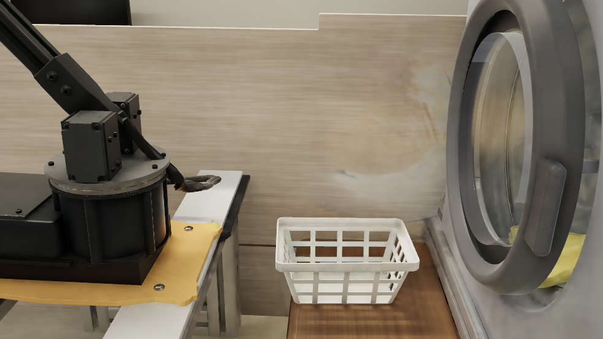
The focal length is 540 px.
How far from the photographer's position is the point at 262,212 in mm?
716

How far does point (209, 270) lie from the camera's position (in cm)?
53.3

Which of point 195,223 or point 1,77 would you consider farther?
point 1,77

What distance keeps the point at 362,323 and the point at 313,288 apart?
0.062 meters

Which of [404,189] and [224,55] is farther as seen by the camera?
[404,189]

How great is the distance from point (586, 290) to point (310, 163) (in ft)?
1.361

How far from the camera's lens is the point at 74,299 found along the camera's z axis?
0.420 meters

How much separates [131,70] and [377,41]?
0.298 meters

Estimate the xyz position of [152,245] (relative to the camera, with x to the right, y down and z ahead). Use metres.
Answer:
(-0.124, 0.063, 0.447)

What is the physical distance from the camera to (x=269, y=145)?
0.679m

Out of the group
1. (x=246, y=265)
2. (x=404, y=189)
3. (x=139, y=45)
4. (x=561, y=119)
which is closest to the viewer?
(x=561, y=119)

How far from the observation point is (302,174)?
692 mm

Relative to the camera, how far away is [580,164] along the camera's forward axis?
0.317 meters

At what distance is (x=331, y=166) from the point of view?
687 millimetres

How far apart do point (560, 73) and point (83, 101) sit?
33.9 cm

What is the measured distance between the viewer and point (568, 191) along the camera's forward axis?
1.055 feet

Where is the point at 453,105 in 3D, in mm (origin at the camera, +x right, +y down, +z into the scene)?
(154, -65, 540)

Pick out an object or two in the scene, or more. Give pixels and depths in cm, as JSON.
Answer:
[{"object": "washing machine door", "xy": [497, 229], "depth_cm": 45.4}, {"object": "white basket", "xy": [364, 277], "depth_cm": 63.4}]
